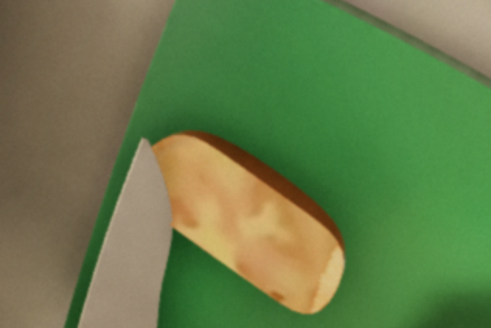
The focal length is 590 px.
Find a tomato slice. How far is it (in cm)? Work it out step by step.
Position in the image: (308, 246)
Edges: (217, 257), (277, 172)
Size in pixels = sqrt((277 - 217)^2 + (257 - 172)^2) = 104 px
Physical size ≈ 2.9 cm
Distance = focal length * physical size / size in pixels = 590 * 2.9 / 104 = 16.5 cm
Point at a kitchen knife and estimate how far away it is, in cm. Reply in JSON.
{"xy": [129, 317], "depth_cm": 18.5}
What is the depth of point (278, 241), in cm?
15.8
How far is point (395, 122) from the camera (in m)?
0.16
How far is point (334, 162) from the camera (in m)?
0.16
